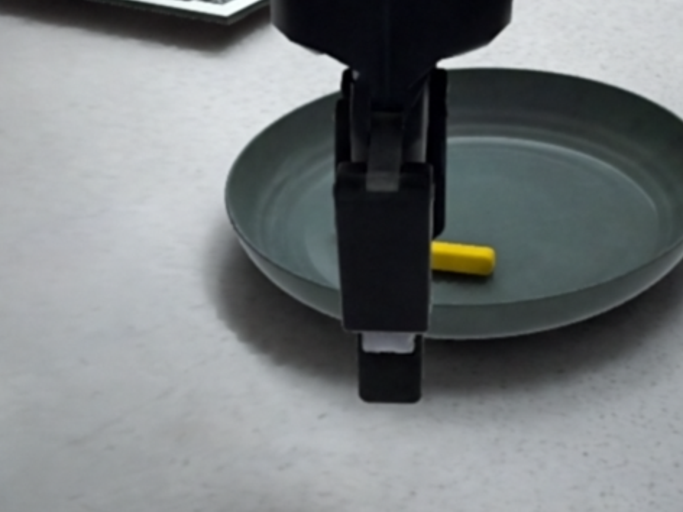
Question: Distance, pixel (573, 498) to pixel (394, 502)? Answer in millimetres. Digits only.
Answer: 71

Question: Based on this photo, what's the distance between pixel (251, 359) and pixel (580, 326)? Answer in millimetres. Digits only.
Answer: 155

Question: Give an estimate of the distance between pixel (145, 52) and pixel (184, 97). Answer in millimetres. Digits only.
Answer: 87

